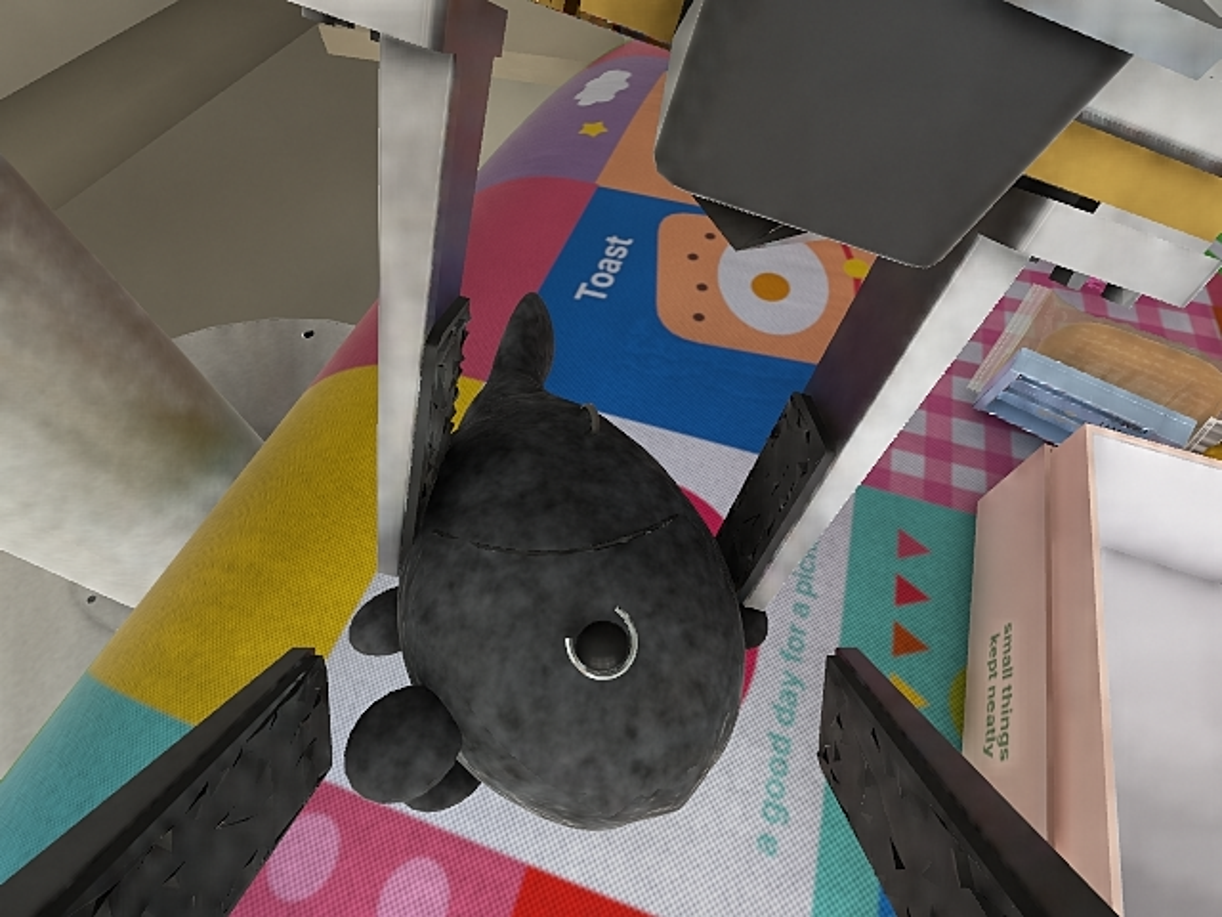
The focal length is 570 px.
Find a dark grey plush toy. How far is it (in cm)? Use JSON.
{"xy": [566, 679], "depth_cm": 8.9}
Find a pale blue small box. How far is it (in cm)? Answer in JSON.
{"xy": [1026, 392], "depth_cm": 28.1}
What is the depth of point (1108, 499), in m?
0.230
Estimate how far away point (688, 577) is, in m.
0.099
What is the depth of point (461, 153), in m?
0.079
